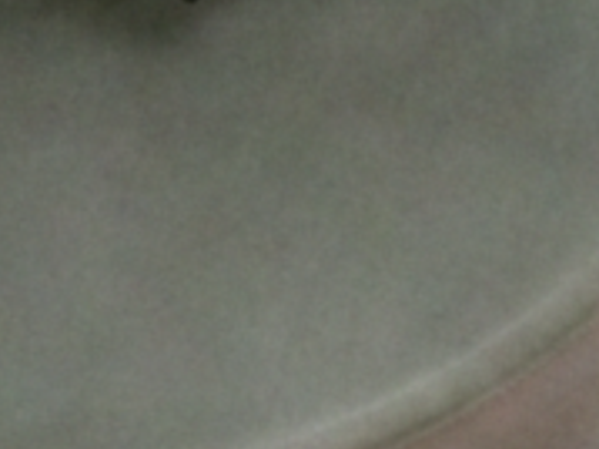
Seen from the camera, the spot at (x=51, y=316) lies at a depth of 141 millimetres.
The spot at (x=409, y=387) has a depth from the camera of 133 millimetres.
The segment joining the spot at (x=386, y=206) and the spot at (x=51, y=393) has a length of 28 millimetres.
